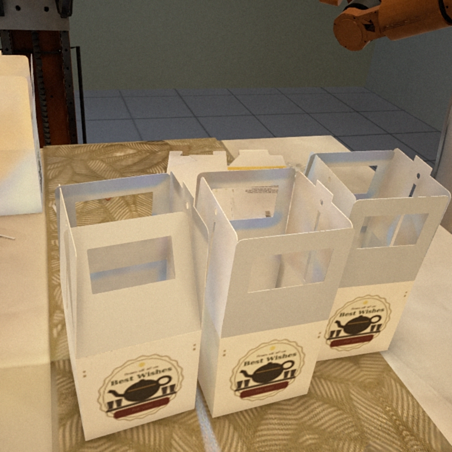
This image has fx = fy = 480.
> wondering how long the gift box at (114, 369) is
21.9 centimetres.
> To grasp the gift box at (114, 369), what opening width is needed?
11.1 centimetres.
